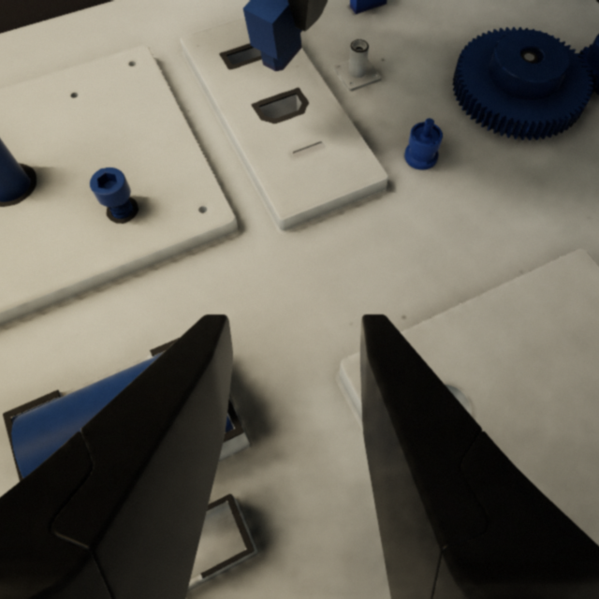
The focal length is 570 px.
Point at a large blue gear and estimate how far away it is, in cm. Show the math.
Position in the image: (500, 73)
Edge pixels: (457, 62), (586, 105)
Size in the image = sqrt((586 - 457)^2 + (105 - 62)^2) = 136 px
Real size ≈ 6.1 cm
Depth = focal length * real size / size in the image = 570 * 6.1 / 136 = 25.6 cm
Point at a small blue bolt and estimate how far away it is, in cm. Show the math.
Position in the image: (111, 196)
Edge pixels: (100, 168), (125, 217)
Size in the image = sqrt((125 - 100)^2 + (217 - 168)^2) = 55 px
Real size ≈ 2.2 cm
Depth = focal length * real size / size in the image = 570 * 2.2 / 55 = 22.8 cm
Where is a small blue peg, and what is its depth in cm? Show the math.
Position in the image: (427, 133)
Edge pixels: (417, 169), (430, 119)
Size in the image = sqrt((430 - 417)^2 + (169 - 119)^2) = 52 px
Real size ≈ 2.3 cm
Depth = focal length * real size / size in the image = 570 * 2.3 / 52 = 25.2 cm
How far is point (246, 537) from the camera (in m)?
0.17
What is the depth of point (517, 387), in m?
0.19
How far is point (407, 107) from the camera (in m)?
0.27
